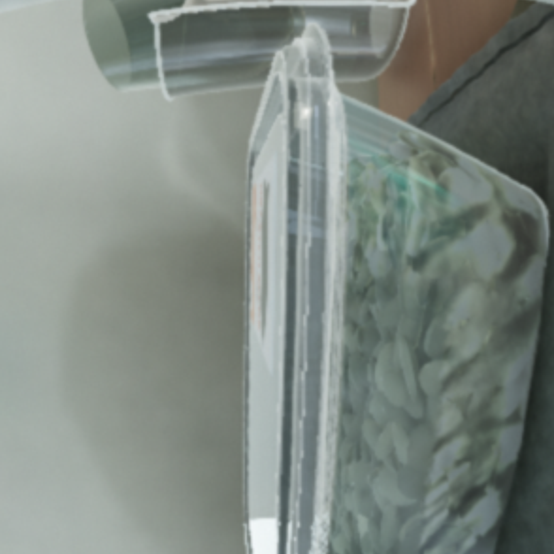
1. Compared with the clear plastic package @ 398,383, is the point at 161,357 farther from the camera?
Yes.
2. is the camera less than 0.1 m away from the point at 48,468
No.
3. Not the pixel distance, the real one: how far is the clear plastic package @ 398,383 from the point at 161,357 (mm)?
Roughly 217 mm.
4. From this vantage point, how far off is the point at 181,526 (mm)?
282 mm, roughly.
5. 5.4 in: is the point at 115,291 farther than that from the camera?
Yes.
